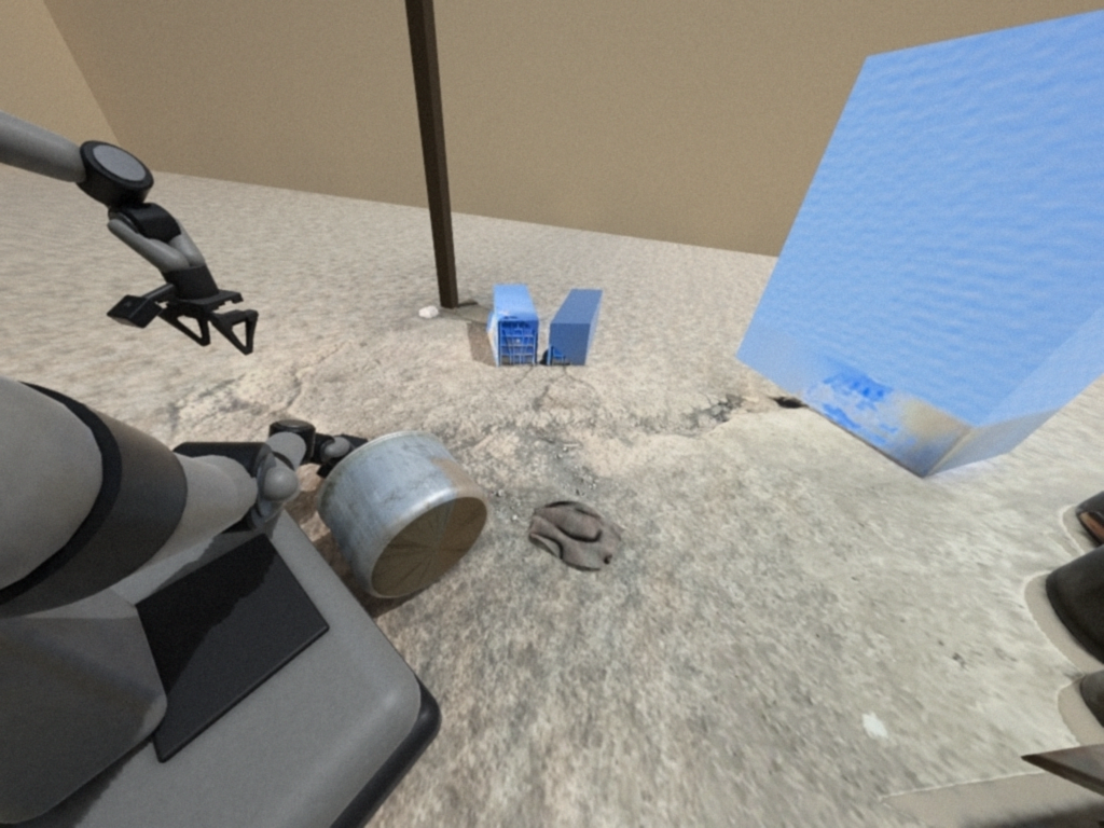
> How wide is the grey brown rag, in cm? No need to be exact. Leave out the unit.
13
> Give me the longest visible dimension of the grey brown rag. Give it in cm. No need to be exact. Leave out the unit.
20
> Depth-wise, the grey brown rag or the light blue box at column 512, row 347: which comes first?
grey brown rag
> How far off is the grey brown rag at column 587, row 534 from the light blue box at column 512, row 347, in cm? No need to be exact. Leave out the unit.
80
